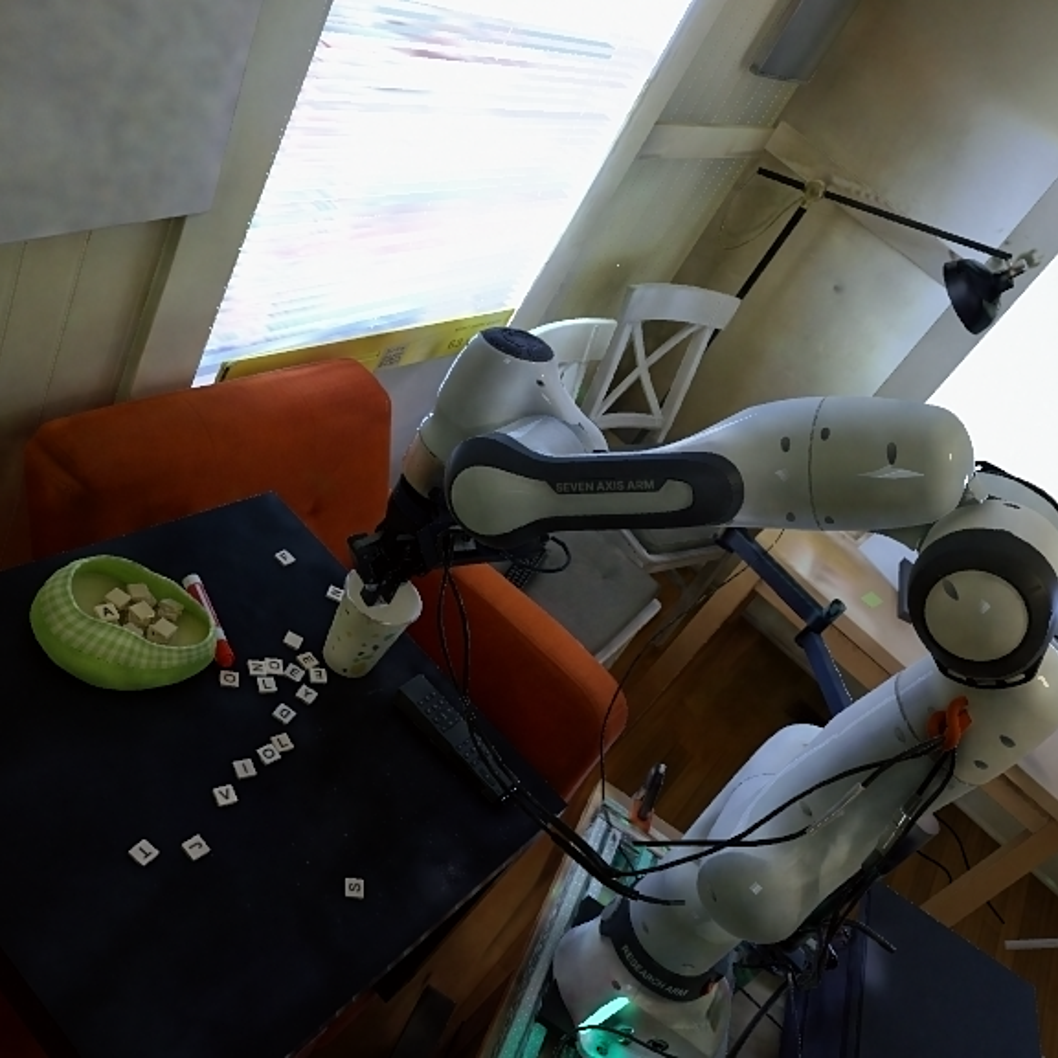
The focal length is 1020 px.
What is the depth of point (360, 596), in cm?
110.8
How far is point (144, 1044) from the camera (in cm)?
78.5
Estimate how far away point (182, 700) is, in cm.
102.0
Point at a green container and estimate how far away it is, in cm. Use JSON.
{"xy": [65, 625], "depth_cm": 95.5}
